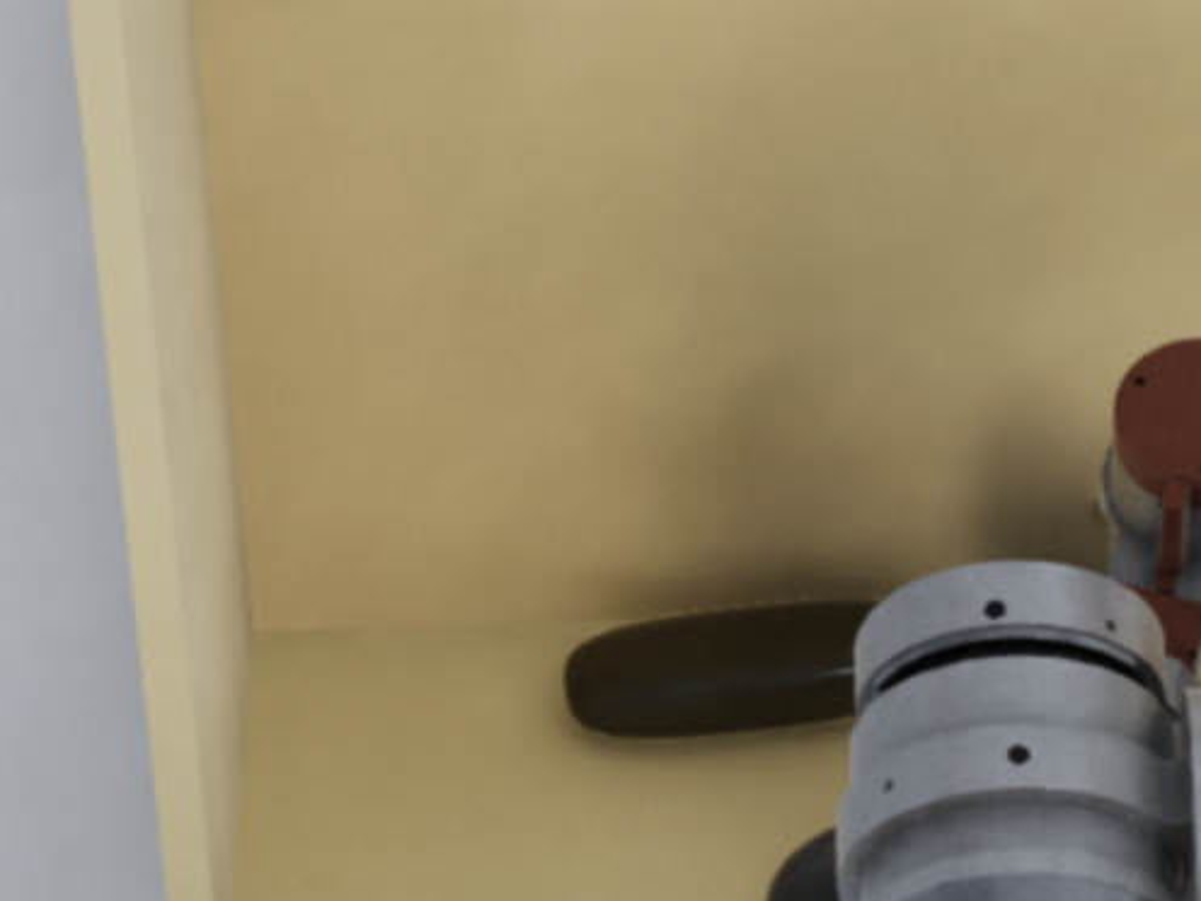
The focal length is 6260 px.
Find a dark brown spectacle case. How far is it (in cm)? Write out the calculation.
Location: (812, 647)
Opposite edges: (717, 608), (731, 733)
Size in the image = sqrt((731 - 717)^2 + (733 - 608)^2) = 126 px
True size: about 5.7 cm
Distance = focal length * true size / size in the image = 6260 * 5.7 / 126 = 283.2 cm
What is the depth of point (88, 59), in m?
2.254
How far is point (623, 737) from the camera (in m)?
2.655
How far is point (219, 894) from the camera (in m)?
2.530
